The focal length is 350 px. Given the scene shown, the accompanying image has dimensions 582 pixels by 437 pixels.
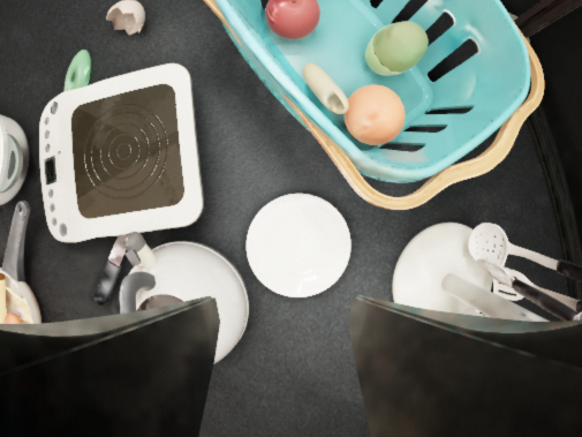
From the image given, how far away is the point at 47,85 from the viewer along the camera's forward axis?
0.309 metres

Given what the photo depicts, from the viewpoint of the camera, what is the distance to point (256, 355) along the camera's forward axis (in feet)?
1.100

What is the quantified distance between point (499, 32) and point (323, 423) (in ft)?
1.385

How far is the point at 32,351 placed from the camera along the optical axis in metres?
0.023

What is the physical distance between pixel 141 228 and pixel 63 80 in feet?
0.679

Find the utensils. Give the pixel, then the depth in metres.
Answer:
(556,306), 0.152 metres

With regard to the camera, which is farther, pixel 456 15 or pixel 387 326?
pixel 456 15

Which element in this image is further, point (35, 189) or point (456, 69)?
point (35, 189)

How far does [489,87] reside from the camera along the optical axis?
0.787ft

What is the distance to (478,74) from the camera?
25.2 cm

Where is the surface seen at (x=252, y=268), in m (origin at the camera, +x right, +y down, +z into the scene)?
(-0.036, 0.046, 0.319)

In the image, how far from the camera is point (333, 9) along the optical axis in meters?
0.314

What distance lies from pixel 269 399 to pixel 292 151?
261 millimetres

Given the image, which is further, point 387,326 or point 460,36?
point 460,36

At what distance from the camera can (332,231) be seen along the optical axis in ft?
1.065

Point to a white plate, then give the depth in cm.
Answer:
(282, 238), 32.7 cm

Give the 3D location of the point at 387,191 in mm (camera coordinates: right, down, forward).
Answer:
(95, -26, 330)

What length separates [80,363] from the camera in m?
0.029

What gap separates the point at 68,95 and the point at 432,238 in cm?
39.3
